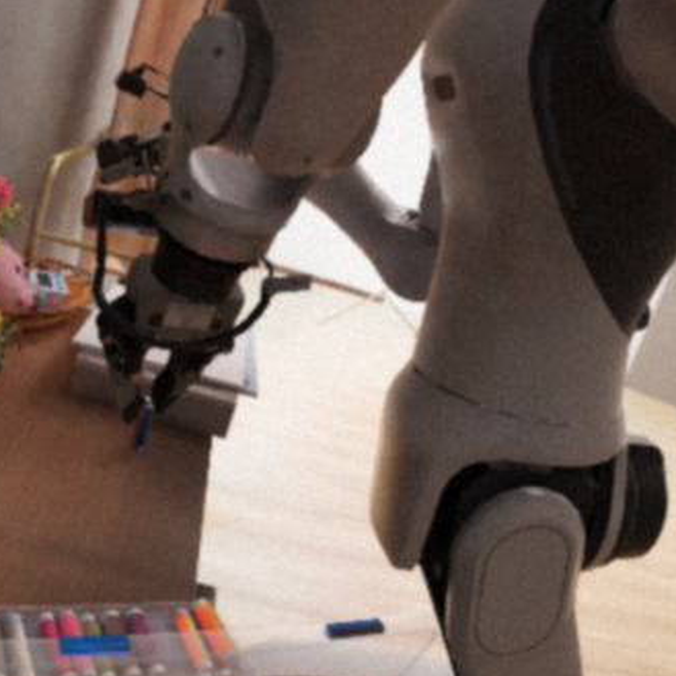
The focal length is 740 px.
Operator: Could you estimate how far pixel <444, 541> is from the camera? Report lengths in inches. Number only.
Robot: 27.1
Operator: Give me the direct distance from pixel <83, 603> to pixel <130, 296>. Report lengths in inches. Number only.
Robot: 10.1
Operator: Camera distance of pixel <570, 292>? Report lengths in inches. Number only.
Robot: 23.6
